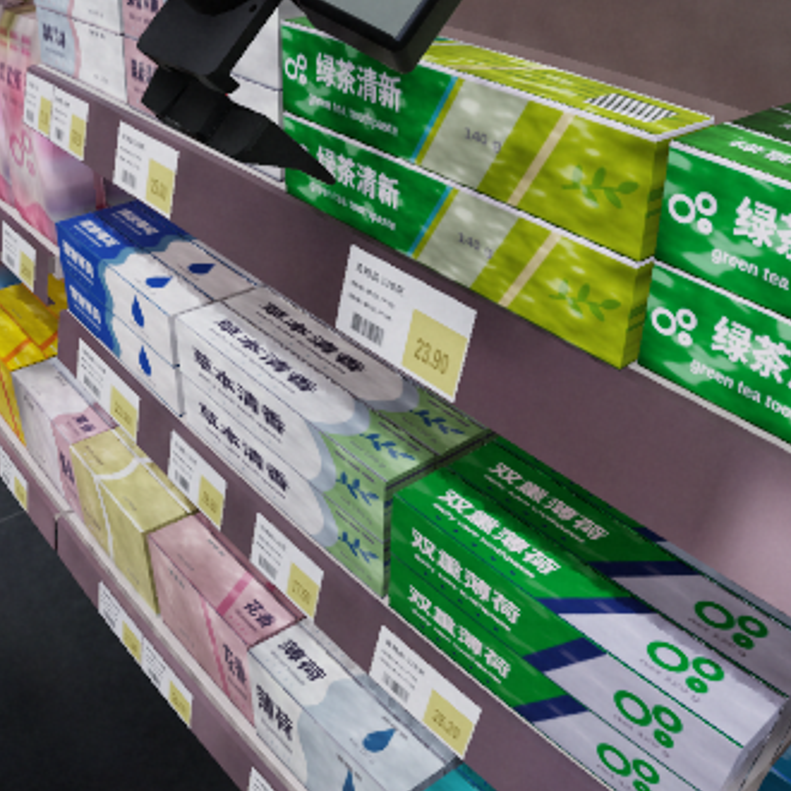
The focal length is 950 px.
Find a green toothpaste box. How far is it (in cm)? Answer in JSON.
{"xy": [571, 168], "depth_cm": 33.7}
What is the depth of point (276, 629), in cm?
68.8
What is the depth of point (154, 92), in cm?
38.3
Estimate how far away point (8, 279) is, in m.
1.205
